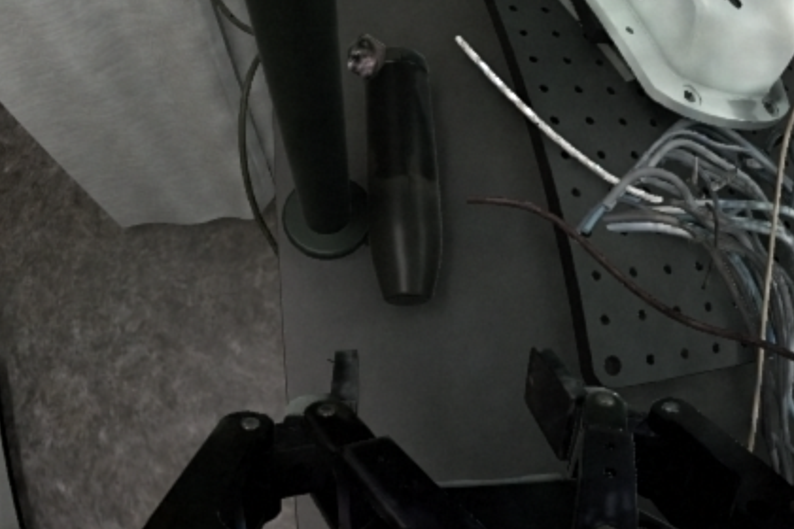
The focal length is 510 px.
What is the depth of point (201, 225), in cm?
132.9
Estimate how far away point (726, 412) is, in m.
0.25
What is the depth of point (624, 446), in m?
0.09
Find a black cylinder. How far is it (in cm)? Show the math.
Position in the image: (411, 153)
Endpoints: (366, 172), (436, 164)
Size in the image = sqrt((436 - 366)**2 + (172 - 164)**2) = 70 px
Real size ~ 3.7 cm
Depth = focal length * real size / size in the image = 510 * 3.7 / 70 = 27.0 cm
